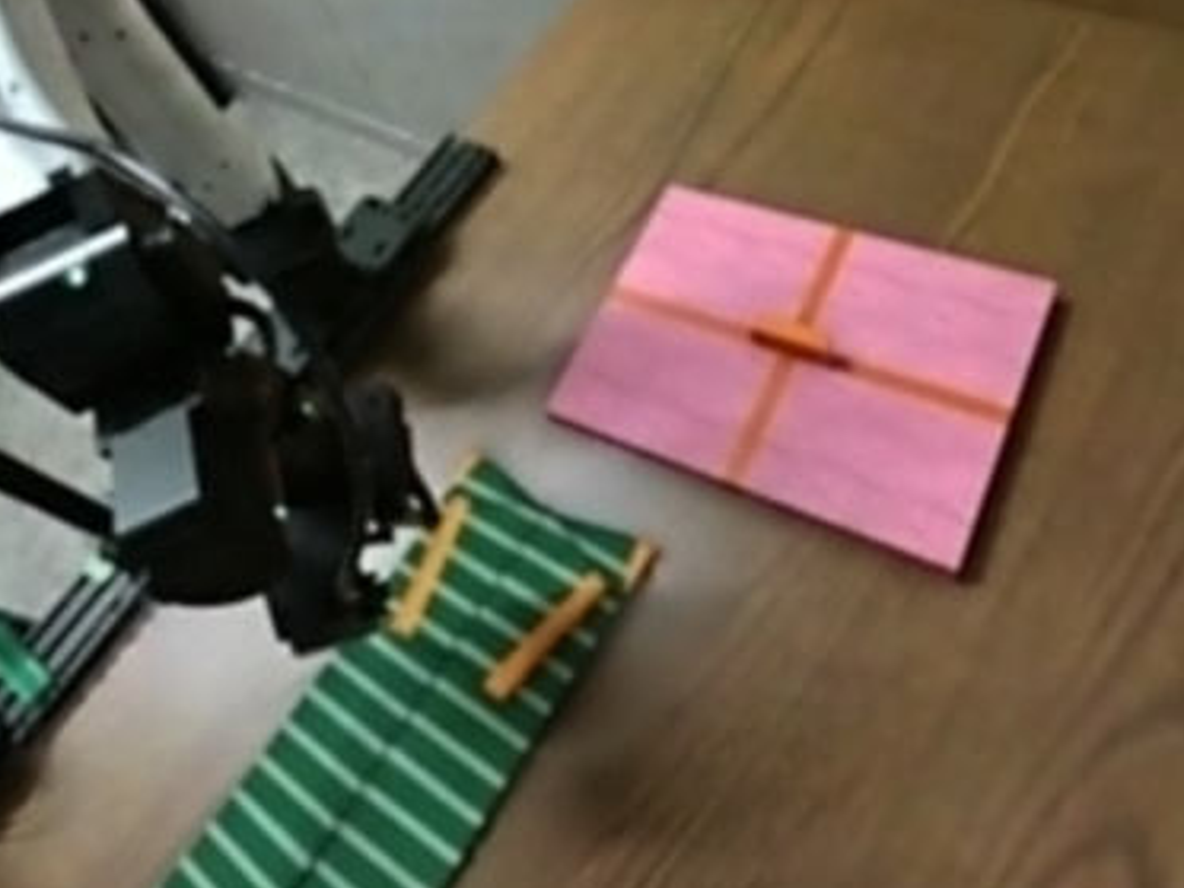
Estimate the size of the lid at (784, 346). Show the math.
True span ≈ 30.4 cm
Edge pixels: (617, 281), (1005, 432)
Span in pixels = √((1005 - 617)² + (432 - 281)²) = 416 px
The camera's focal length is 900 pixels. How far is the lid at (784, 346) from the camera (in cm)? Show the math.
Distance from the camera = focal length · true span / span in pixels = 900 · 30.4 / 416 = 65.8 cm
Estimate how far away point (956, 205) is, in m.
0.719
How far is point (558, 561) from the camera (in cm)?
63.6
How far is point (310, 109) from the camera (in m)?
2.045
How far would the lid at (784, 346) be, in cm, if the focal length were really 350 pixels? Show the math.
Distance from the camera = focal length · true span / span in pixels = 350 · 30.4 / 416 = 25.6 cm
